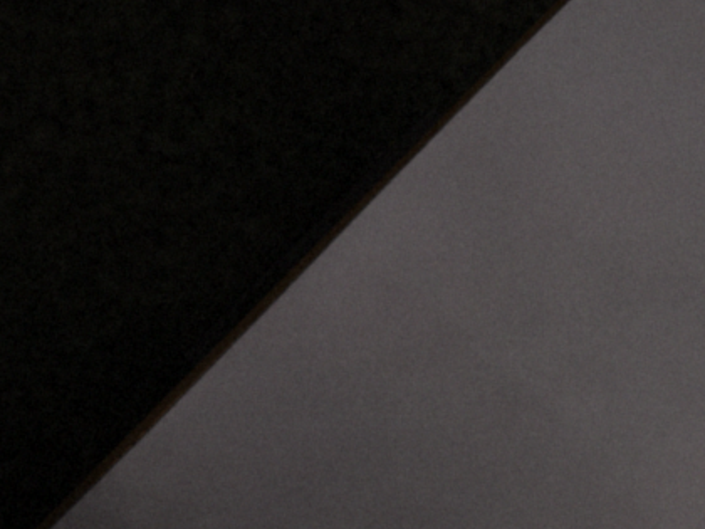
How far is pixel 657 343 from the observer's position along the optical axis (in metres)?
0.23

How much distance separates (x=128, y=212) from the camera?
0.86 meters

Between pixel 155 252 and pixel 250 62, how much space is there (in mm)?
202

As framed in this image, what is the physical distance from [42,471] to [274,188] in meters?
0.34

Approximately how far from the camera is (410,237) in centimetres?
21.9

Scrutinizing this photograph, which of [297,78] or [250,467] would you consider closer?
[250,467]

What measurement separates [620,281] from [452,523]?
0.07 m

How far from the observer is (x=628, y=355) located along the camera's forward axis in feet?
0.76

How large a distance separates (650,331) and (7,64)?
0.75m

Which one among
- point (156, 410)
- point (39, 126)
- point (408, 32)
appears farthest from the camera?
point (408, 32)

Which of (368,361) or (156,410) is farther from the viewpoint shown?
(156,410)

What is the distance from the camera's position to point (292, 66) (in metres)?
0.89

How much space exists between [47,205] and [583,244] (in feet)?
2.33

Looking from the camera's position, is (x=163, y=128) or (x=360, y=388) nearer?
(x=360, y=388)

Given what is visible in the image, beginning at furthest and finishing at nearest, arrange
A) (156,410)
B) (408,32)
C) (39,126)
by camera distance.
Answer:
(408,32) → (39,126) → (156,410)

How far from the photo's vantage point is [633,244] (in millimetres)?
230

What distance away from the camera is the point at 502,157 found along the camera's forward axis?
0.22m

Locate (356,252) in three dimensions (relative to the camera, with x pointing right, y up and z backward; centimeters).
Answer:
(0.1, 0.3, -21.7)

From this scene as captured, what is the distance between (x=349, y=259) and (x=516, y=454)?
63 millimetres

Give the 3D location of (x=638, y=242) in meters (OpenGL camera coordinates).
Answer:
(0.071, 0.005, -0.231)

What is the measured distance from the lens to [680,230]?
0.764 feet

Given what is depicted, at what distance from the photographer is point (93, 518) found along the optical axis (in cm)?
20.7

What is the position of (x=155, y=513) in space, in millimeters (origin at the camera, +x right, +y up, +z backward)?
(-45, -56, -210)
